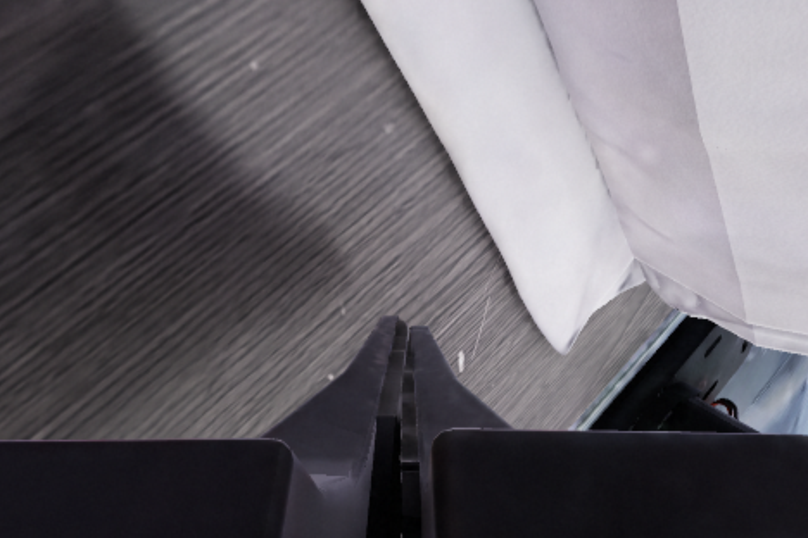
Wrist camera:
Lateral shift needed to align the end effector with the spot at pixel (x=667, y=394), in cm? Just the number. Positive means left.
-12.1
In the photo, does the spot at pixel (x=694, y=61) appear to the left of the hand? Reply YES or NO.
NO
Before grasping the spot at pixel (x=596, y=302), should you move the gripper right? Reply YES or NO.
YES
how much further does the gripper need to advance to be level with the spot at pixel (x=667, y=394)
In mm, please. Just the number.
78
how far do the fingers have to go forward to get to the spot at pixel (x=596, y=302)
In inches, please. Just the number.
2.6
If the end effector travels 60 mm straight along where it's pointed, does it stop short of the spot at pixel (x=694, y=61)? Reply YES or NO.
NO
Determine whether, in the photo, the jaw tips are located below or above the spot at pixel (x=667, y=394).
above
